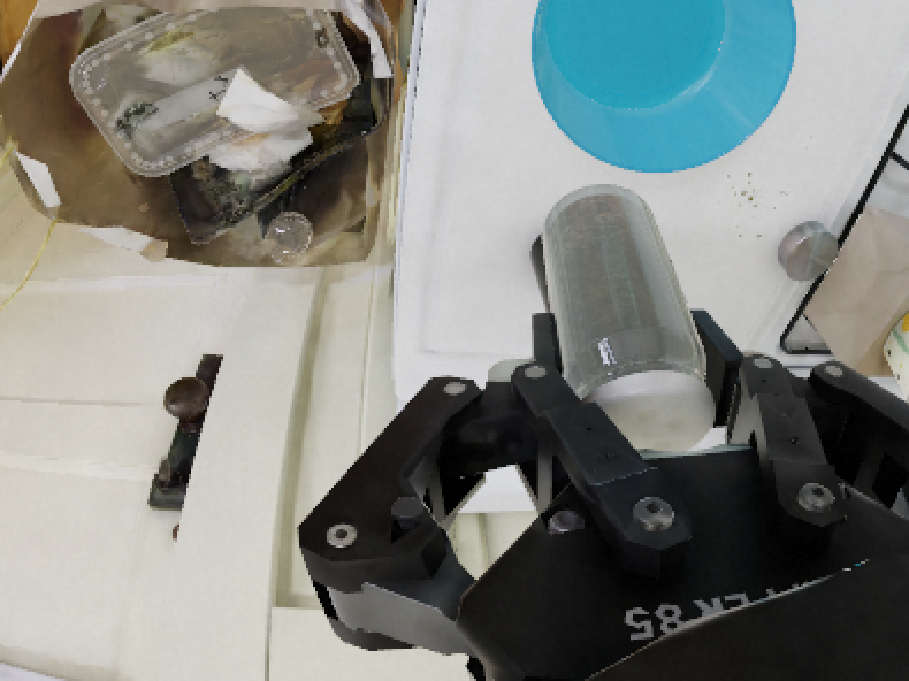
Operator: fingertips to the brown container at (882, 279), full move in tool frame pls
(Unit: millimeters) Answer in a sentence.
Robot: Move the gripper 233 millimetres to the right, 30 millimetres down and 153 millimetres forward.
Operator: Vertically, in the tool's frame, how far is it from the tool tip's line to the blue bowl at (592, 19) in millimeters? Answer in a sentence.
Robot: The blue bowl is 115 millimetres up.
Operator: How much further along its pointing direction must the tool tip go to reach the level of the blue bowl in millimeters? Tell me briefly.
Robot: Still 110 millimetres.
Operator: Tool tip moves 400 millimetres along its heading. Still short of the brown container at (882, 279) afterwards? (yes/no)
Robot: no
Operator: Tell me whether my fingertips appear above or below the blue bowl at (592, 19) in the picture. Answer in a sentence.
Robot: In the picture, the fingertips are below the blue bowl at (592, 19).
